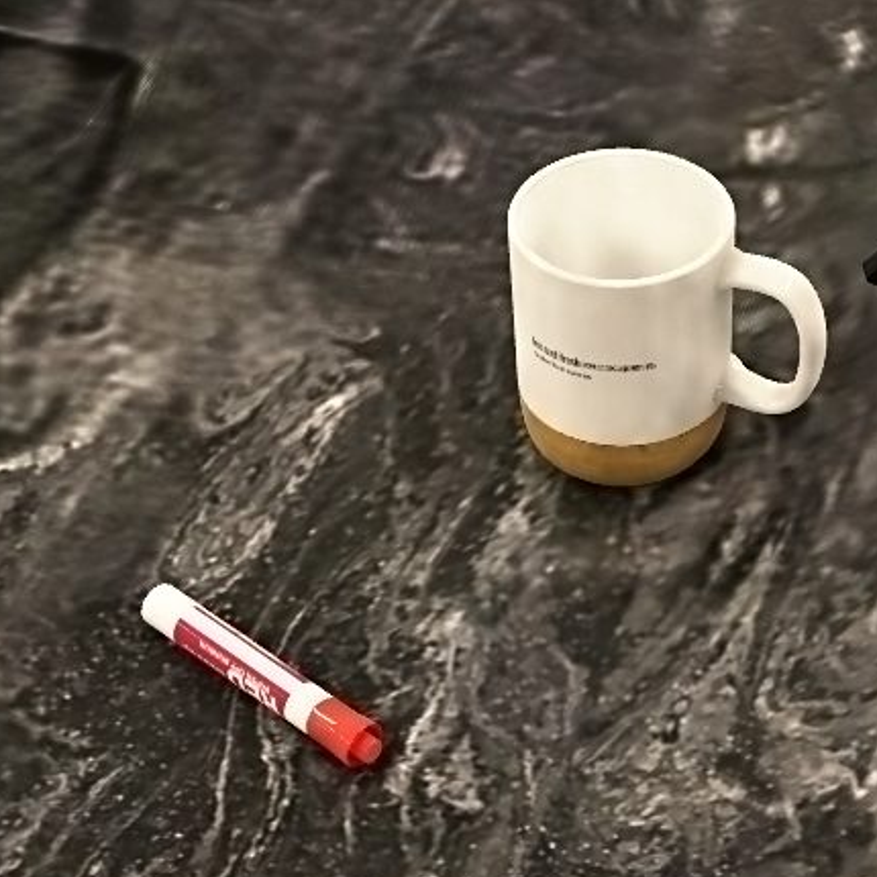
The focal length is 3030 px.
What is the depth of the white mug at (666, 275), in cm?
122.1
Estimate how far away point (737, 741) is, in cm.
113.5
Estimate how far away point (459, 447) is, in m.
1.255
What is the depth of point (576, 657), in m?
1.167
